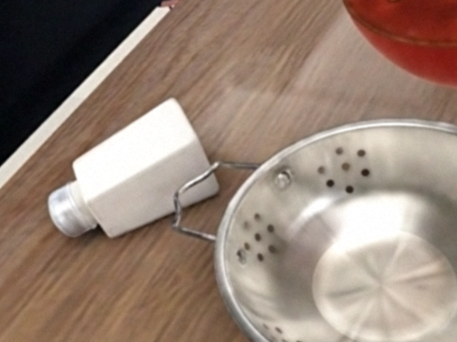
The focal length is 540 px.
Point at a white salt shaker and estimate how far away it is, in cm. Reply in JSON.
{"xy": [132, 186], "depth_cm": 23.1}
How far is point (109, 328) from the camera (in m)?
0.217
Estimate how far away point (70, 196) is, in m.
0.241
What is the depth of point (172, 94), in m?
0.313
